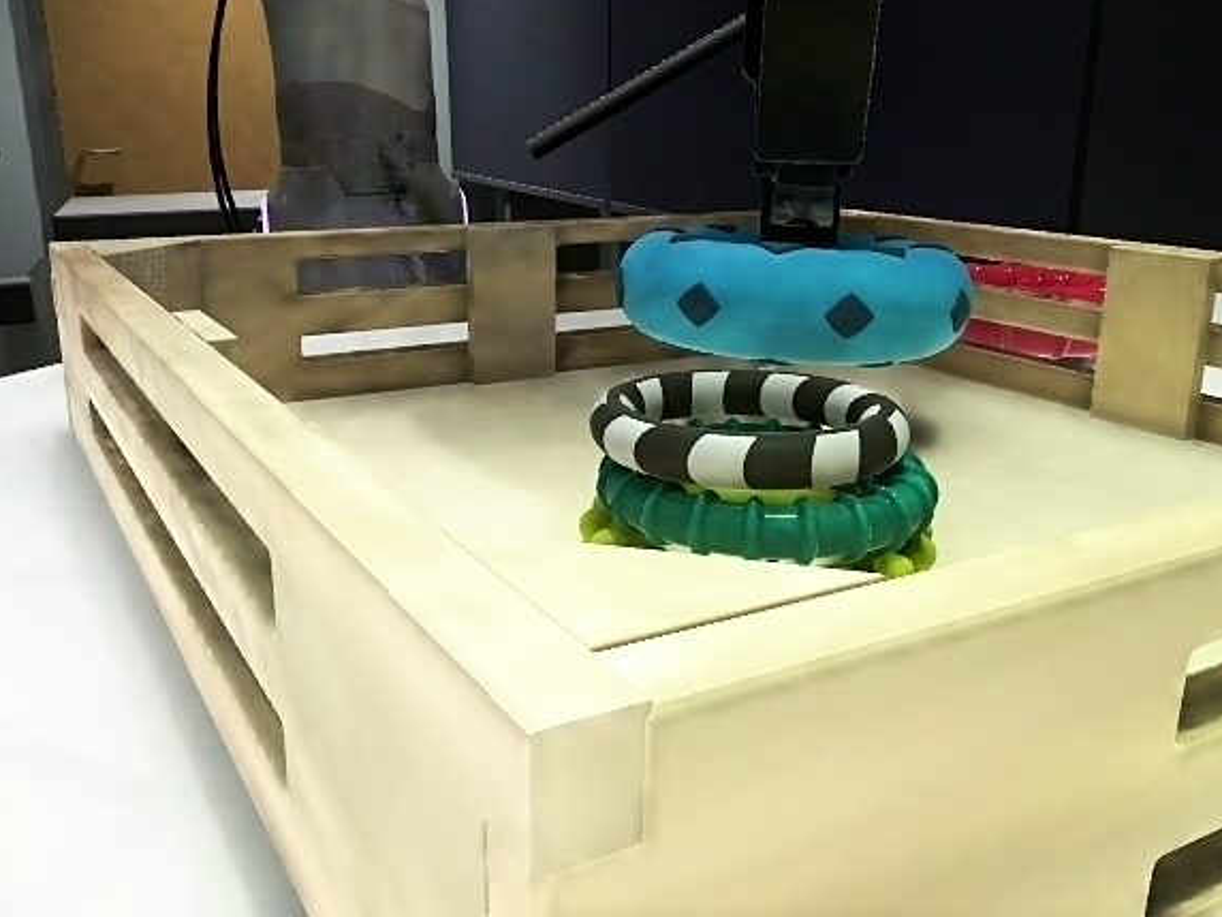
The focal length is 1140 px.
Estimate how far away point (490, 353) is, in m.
0.379
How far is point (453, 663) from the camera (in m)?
0.076
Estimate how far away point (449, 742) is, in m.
0.079
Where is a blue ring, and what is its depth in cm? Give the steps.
Pixel: (851, 306)
Edge pixels: (615, 287), (974, 307)
Apparent size = √((974 - 615)² + (307 - 287)²) = 360 px
Actual size ≈ 9.2 cm
Distance = focal length × actual size / apparent size = 1140 × 9.2 / 360 = 29.1 cm
